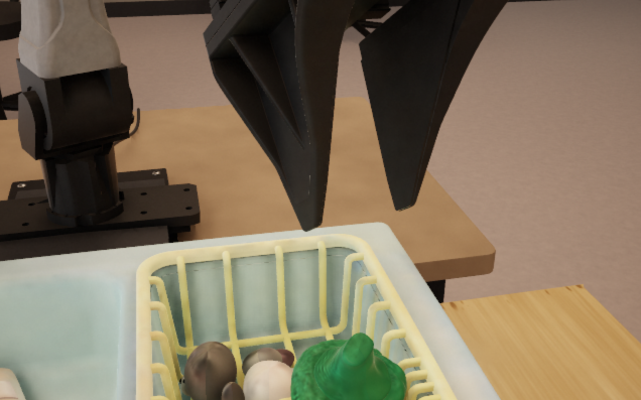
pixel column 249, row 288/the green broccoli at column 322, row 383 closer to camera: green broccoli at column 322, row 383
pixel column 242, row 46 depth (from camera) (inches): 10.5
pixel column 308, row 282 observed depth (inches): 17.0
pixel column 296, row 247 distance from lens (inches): 16.6
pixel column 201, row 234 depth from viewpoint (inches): 26.6
